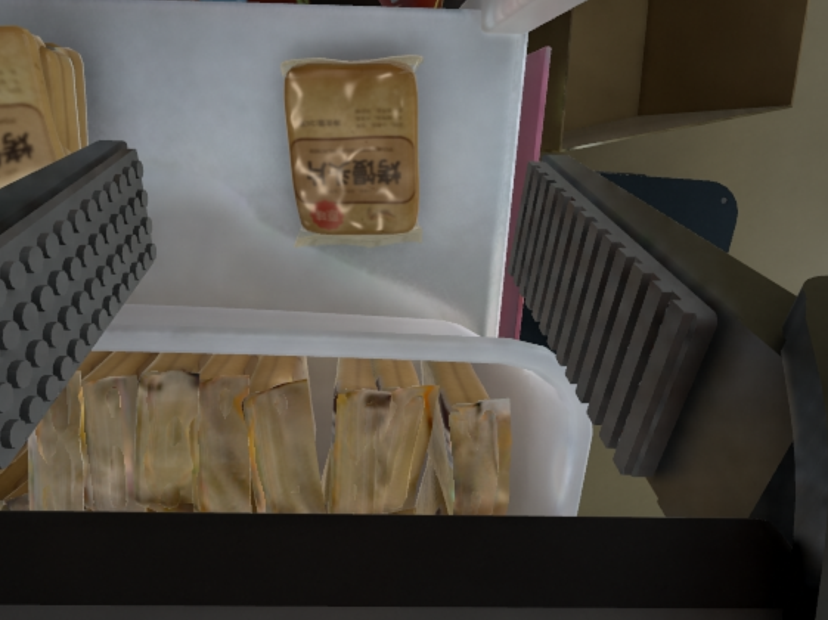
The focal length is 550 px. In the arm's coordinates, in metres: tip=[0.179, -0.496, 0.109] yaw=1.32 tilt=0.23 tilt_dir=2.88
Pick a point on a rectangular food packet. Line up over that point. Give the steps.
Rectangular food packet: at (356, 118)
Spot straight below the gripper: (340, 167)
Offset right in the picture ~ 0.005 m
Offset up in the picture ~ 0.019 m
Picture right, in the arm's axes = (cos(yaw), sin(yaw)) = (cos(1.32), sin(1.32)) = (0.248, 0.969)
Picture up, in the arm's axes = (-sin(yaw), cos(yaw)) = (-0.969, 0.248)
Move = offset right * picture right + offset up * picture up = 0.005 * (0.248, 0.969) + 0.019 * (-0.969, 0.248) = (-0.017, 0.010) m
Target = tip + move = (0.179, -0.496) + (-0.017, 0.010) = (0.162, -0.486) m
Distance to move = sqrt((-0.017)**2 + 0.010**2) = 0.01972 m
Lined up already (within 0.02 m)? 0.01972 < 0.02, so yes
